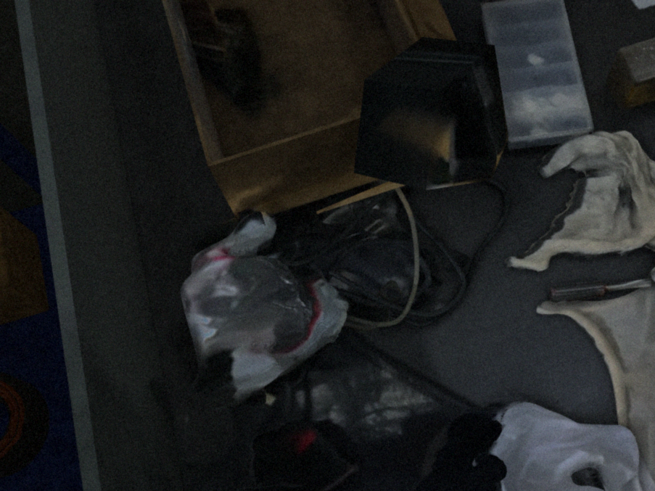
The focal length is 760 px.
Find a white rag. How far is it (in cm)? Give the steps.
Location: (632, 207)
Endpoints: (595, 130), (609, 253)
Apparent size = sqrt((609 - 595)^2 + (253 - 130)^2) = 124 px
Actual size ≈ 15.7 cm
Distance from the camera = focal length * actual size / apparent size = 760 * 15.7 / 124 = 96.2 cm
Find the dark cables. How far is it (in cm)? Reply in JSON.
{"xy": [339, 237], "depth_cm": 90.5}
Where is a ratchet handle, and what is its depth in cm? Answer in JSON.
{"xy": [582, 289], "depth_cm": 89.4}
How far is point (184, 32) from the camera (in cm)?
96.9
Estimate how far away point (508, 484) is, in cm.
81.5
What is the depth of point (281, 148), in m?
0.802
